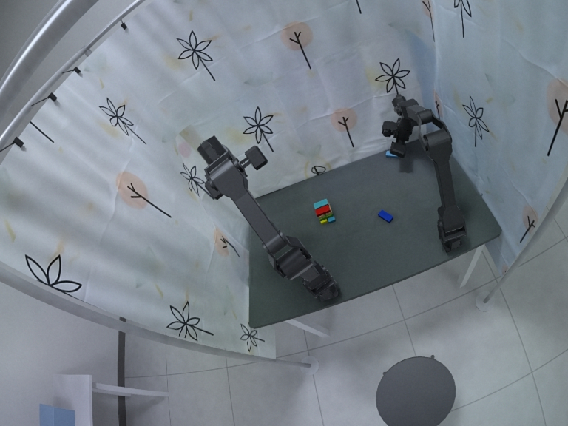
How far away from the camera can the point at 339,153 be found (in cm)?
120.1

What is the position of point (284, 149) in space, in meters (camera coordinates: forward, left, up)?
(1.175, -0.002, 0.268)

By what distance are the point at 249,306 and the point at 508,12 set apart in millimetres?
1193

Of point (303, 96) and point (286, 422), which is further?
point (286, 422)

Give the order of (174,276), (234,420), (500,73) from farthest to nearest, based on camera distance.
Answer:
(234,420)
(174,276)
(500,73)

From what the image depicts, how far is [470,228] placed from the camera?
0.85m

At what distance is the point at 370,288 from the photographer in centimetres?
91.2

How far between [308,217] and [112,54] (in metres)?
0.98

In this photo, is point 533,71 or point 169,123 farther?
point 169,123

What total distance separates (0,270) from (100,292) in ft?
0.71

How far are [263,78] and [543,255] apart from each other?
5.926 feet

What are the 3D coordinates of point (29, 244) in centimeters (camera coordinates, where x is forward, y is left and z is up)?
(36.0, 44.9, -5.6)

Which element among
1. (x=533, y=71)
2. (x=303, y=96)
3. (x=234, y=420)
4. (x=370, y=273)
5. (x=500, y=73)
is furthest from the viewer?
(x=234, y=420)

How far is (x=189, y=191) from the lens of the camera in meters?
0.98

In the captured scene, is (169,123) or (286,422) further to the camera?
(286,422)

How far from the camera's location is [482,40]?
44.5 centimetres

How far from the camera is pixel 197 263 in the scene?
817 mm

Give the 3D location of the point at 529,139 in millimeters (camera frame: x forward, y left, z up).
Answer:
(461, -553, 166)

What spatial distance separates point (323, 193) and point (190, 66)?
0.73 metres

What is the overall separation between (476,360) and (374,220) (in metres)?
1.03

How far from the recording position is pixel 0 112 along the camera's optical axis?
13.9 cm

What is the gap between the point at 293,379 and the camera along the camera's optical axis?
1521mm

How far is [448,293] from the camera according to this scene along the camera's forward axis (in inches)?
54.98
